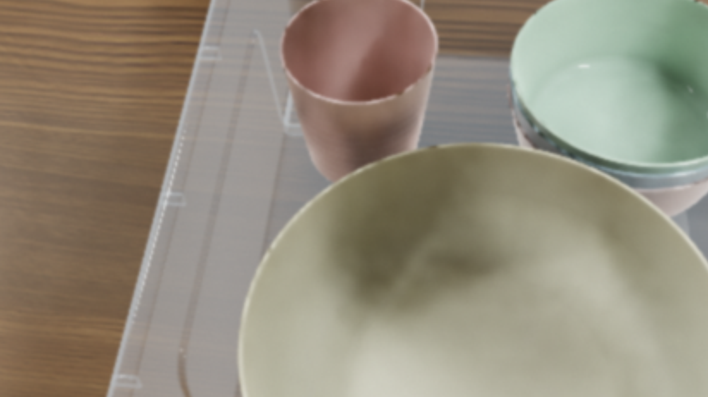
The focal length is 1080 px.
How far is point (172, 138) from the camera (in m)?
0.621
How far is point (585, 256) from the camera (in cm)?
50.3
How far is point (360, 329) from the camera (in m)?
0.500
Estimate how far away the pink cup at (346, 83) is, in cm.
52.2
